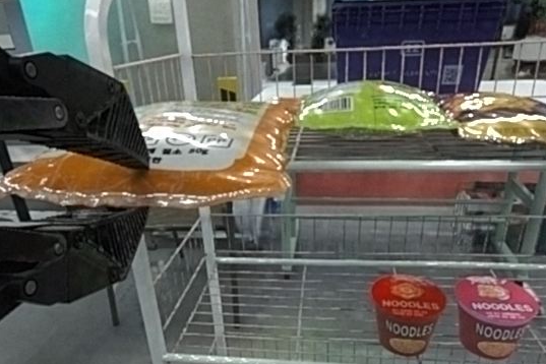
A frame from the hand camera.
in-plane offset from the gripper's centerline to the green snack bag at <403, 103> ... right 6.8 in, up 3.4 in
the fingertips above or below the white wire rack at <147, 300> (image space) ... above
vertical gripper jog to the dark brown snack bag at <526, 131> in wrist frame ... up 2.0 in
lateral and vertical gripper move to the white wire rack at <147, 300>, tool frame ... left 4.7 in, down 5.5 in
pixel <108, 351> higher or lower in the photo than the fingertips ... lower
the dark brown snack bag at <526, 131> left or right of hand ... right
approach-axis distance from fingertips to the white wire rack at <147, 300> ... 10.5 in
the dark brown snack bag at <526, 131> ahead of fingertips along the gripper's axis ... 8.3 in
